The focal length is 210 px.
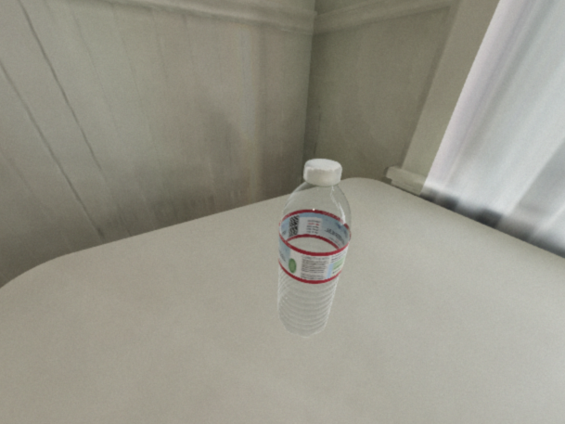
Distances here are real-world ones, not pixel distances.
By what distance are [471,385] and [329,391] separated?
142 millimetres

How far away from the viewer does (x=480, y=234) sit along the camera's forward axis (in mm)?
413

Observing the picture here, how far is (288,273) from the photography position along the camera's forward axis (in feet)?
0.611

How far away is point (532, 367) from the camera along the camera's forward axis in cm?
21.4

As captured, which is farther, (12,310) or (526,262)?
(526,262)

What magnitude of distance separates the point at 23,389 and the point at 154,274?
146mm

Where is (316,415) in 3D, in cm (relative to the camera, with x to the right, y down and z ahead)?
(3.0, 18.0, 18.0)

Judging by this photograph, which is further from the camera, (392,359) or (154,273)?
(154,273)

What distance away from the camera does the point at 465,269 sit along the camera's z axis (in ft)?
1.086

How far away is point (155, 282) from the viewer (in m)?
0.296

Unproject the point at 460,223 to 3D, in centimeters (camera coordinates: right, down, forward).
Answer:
(38.6, 2.6, 44.6)

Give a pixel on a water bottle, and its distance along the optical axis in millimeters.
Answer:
(328, 212), 152 millimeters

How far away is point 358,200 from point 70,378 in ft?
1.777

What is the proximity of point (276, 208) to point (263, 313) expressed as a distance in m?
0.257

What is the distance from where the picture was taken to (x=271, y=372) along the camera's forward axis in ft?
0.678

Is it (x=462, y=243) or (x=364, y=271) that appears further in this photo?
(x=462, y=243)

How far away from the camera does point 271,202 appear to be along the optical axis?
500 millimetres

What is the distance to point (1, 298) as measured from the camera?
0.887 feet
